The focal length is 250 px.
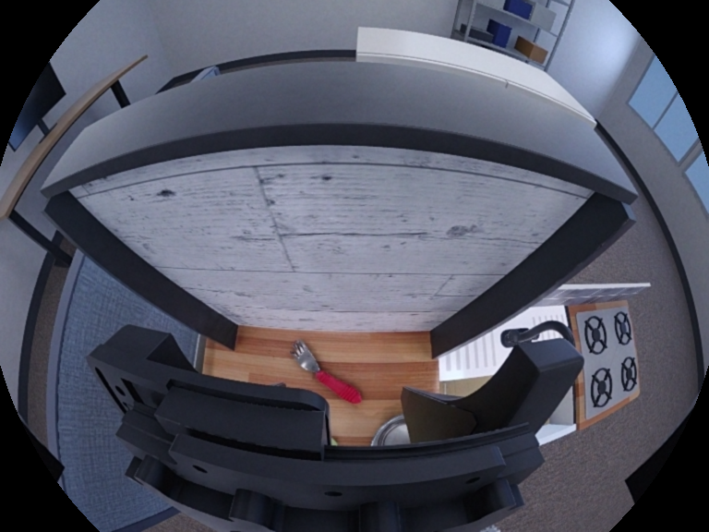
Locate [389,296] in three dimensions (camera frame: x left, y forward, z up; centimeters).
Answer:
(-3.3, 23.6, -2.8)

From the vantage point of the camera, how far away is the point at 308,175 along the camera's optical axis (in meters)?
0.100

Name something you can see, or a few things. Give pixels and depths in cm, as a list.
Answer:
- fork [353, 393]: 33.9 cm

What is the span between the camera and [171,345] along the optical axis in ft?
0.157

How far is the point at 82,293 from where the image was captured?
162mm

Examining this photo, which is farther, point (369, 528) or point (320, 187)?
point (320, 187)

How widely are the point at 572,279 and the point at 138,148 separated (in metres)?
1.614

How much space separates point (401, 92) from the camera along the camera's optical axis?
0.245 feet

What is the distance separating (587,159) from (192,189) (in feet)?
0.604

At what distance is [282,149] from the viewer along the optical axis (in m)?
0.087

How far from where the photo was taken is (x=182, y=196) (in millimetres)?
106

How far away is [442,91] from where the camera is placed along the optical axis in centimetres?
7.8

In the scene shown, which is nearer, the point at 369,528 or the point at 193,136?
the point at 369,528

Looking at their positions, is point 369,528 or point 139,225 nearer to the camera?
point 369,528

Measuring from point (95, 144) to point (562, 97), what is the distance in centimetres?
115.9

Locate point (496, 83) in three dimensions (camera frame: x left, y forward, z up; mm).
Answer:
(-416, 527, 536)

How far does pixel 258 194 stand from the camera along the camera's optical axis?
110 mm

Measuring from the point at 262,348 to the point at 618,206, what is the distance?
0.443m
